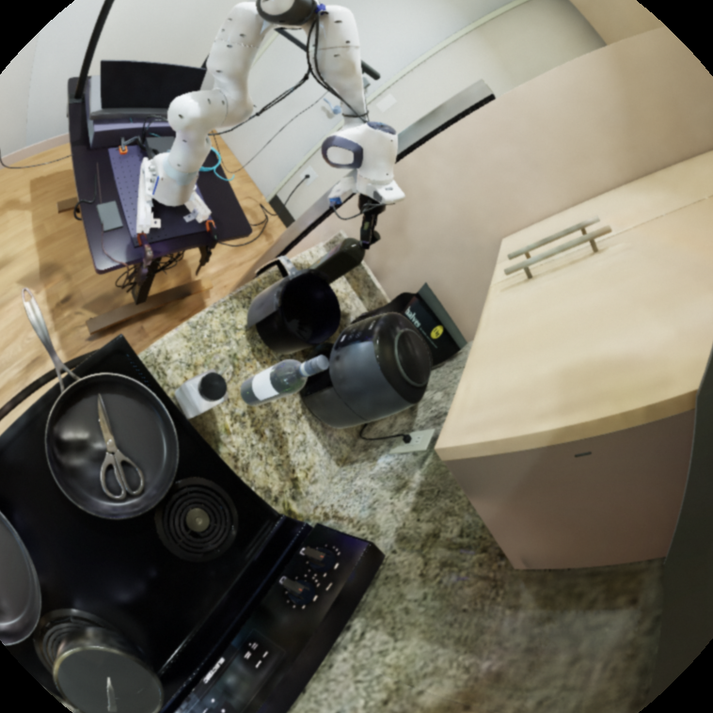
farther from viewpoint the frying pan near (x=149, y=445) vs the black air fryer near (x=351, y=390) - The black air fryer.
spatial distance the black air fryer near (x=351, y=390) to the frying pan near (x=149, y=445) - 18.7 inches.
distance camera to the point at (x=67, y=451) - 15.3 inches.
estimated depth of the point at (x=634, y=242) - 12.6 inches.
